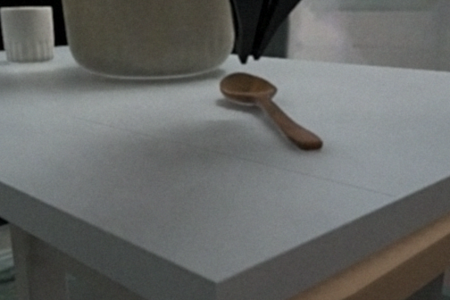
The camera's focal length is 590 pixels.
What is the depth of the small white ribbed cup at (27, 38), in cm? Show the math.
True span ≈ 6.9 cm
Opposite edges: (25, 7), (29, 63)
Apparent span = √((29 - 25)² + (63 - 7)²) = 56 px
Depth = focal length × true span / apparent span = 590 × 6.9 / 56 = 72.7 cm
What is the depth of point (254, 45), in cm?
38.0
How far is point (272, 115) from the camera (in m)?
0.365
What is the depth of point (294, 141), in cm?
31.4
